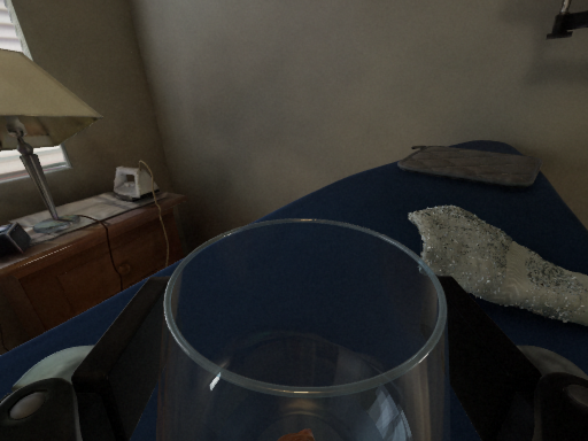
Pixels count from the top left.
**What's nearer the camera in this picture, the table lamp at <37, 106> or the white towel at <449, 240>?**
That would be the white towel.

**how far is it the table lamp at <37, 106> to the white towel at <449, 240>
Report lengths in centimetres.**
Roughly 104.4 cm.

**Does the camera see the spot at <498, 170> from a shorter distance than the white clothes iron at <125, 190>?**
yes

